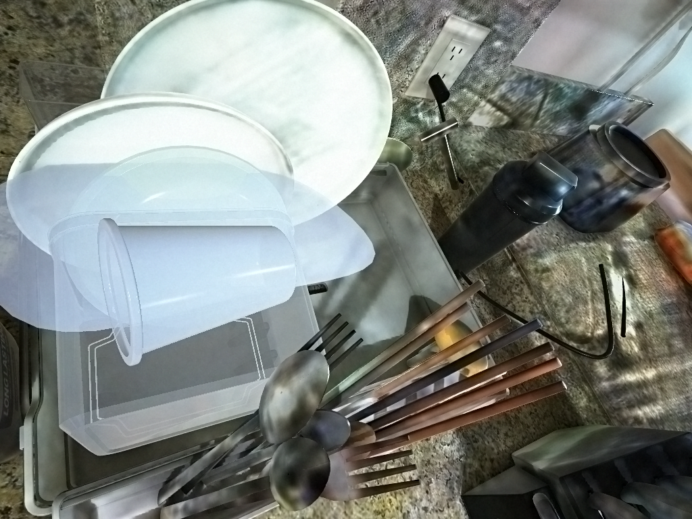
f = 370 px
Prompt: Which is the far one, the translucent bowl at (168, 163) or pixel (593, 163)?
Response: pixel (593, 163)

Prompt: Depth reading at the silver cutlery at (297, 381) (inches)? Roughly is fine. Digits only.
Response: 8

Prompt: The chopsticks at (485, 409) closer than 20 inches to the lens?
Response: yes

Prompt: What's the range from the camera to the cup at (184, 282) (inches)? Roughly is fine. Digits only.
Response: 7

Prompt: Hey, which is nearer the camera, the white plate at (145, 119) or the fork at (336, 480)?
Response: fork

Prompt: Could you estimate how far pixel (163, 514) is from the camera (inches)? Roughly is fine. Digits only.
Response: 11

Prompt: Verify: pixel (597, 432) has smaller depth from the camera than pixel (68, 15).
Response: no

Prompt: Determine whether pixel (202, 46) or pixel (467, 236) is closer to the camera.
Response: pixel (202, 46)

